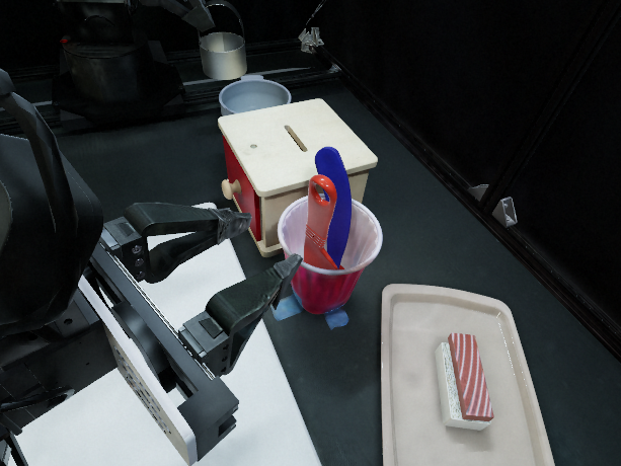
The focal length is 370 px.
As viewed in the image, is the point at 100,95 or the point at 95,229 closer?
the point at 95,229

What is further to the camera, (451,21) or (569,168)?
(451,21)

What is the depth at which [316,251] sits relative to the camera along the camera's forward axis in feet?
1.07

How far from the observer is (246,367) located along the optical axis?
365 millimetres

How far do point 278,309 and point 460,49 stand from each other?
1.397 ft

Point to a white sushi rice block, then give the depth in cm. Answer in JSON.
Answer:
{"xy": [446, 392], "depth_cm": 34.5}

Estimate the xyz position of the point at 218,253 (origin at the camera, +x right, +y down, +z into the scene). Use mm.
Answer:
(-112, 25, 454)

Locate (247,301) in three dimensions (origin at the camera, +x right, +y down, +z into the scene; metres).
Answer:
(-0.031, 0.034, 0.187)

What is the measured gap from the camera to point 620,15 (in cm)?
33.3

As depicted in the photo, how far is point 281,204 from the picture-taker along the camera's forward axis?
0.41 meters

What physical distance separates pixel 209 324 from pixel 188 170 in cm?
42.9

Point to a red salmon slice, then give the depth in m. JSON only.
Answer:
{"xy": [469, 381], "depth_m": 0.339}

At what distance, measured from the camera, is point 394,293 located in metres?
0.43

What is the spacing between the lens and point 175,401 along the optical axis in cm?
34.0

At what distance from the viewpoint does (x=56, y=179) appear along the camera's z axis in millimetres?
89

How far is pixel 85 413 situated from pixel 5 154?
1.008ft

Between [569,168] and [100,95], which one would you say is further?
[100,95]

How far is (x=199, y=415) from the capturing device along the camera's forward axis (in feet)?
0.50

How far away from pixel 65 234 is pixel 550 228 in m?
0.51
